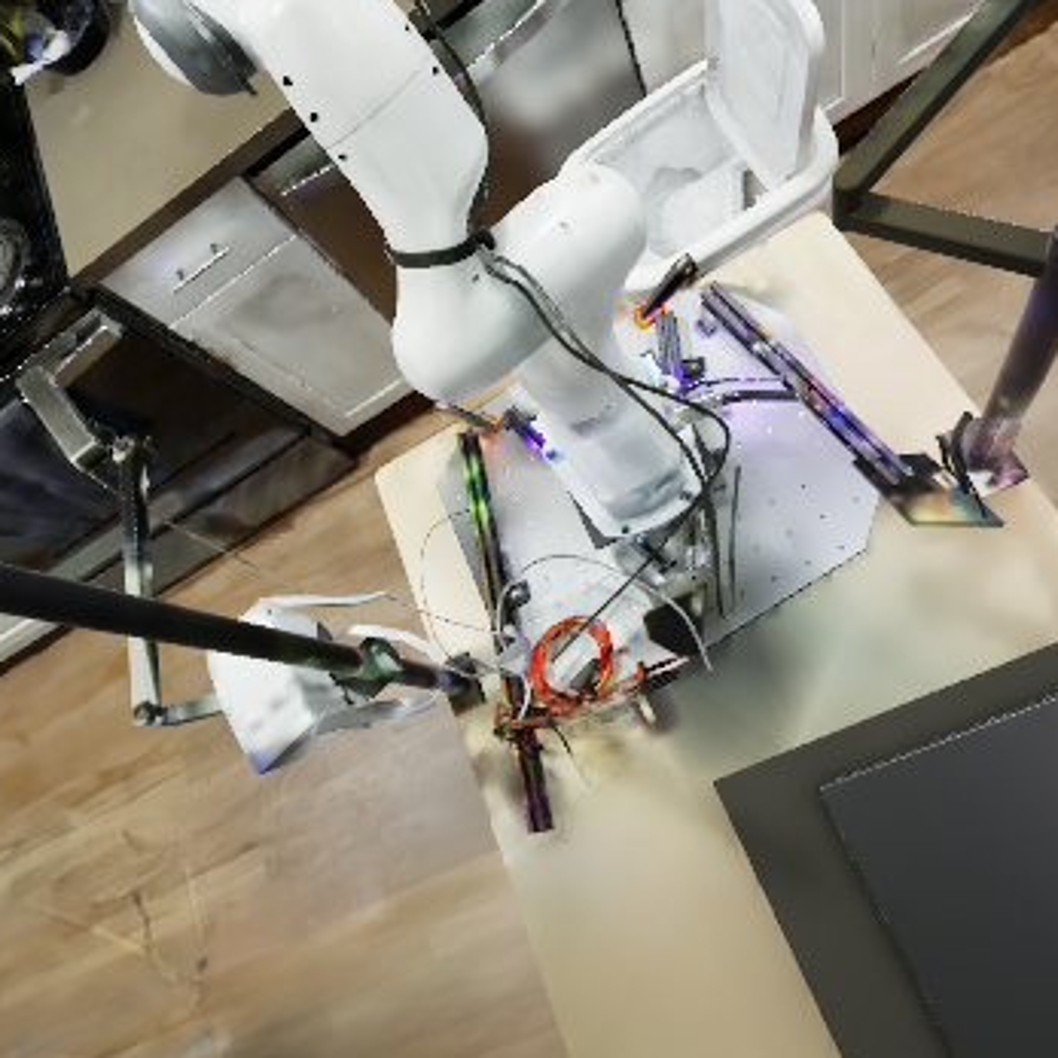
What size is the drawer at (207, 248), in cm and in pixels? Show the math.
Physical size ≈ 29.4 cm
Edges: (134, 304), (267, 204)
Size in pixels = sqrt((267 - 134)^2 + (304 - 204)^2) = 166 px
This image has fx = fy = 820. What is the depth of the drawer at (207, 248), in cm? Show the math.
Depth = focal length * physical size / size in pixels = 820 * 29.4 / 166 = 145.2 cm
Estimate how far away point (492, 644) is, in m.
1.073
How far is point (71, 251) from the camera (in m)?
1.334
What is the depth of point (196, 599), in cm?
224.2
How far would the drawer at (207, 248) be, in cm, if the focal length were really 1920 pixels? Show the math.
Depth = focal length * physical size / size in pixels = 1920 * 29.4 / 166 = 340.0 cm
